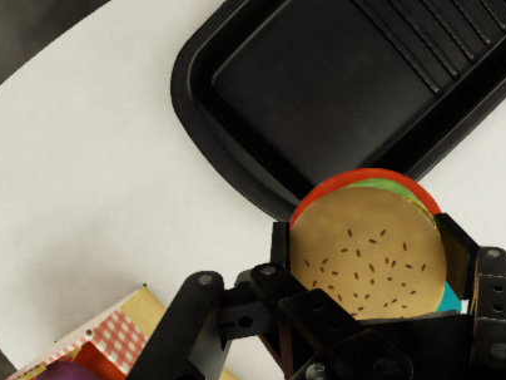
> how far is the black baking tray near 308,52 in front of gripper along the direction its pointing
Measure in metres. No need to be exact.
0.09 metres in the pointing direction.
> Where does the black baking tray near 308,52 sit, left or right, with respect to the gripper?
I'm going with left.
